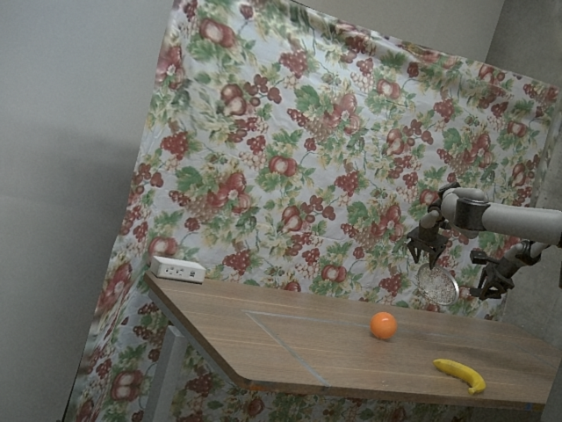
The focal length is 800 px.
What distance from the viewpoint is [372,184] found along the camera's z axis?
8.472 feet

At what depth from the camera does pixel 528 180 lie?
115.83 inches

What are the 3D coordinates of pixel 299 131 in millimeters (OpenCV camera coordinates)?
(57, -238, 2390)

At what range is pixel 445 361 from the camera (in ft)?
6.946

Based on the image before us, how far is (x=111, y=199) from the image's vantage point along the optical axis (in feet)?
9.511

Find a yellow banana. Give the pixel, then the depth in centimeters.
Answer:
(455, 368), 210.0 centimeters

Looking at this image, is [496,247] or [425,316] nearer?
[425,316]

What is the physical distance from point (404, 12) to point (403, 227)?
1005 millimetres

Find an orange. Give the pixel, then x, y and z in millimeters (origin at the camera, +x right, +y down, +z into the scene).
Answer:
(378,326), at (274, 327, 2255)

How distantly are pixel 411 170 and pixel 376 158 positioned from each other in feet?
0.520

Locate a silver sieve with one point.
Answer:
(474,294)

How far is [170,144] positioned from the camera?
2.216 m

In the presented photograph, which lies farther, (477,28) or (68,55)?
(477,28)

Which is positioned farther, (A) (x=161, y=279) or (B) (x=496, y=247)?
(B) (x=496, y=247)

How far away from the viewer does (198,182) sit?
2.293 metres

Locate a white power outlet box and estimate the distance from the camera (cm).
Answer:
[162, 269], 224.5 cm

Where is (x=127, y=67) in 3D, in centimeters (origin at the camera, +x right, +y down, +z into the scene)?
(-54.0, -50.6, 280.7)

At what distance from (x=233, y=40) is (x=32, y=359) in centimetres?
146.6

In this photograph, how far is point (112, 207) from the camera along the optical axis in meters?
2.910

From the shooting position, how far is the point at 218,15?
2.168 metres

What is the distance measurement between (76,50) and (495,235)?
1626mm
